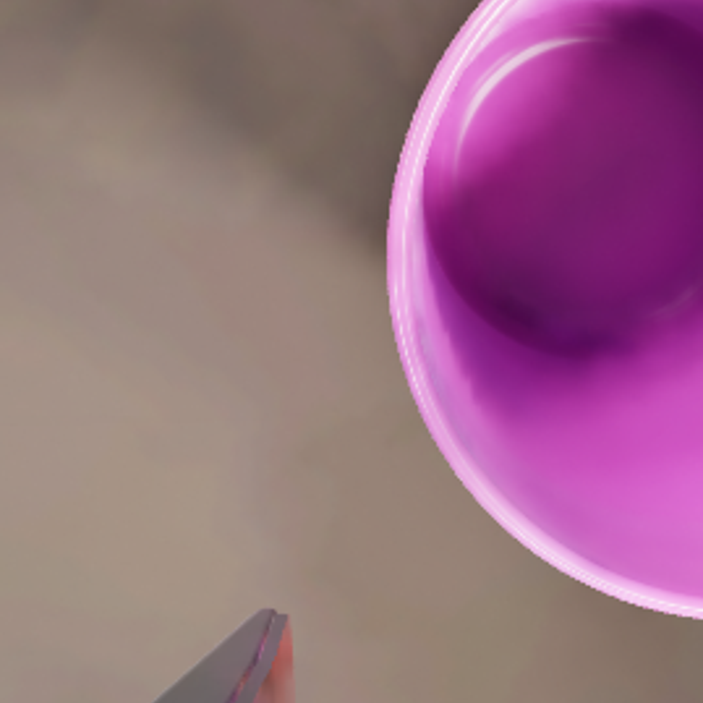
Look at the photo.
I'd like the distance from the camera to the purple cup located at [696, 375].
20.9 cm
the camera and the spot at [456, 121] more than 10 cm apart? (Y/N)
Y
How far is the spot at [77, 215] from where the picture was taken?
22.0 cm
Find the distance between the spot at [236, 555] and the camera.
23.3 cm
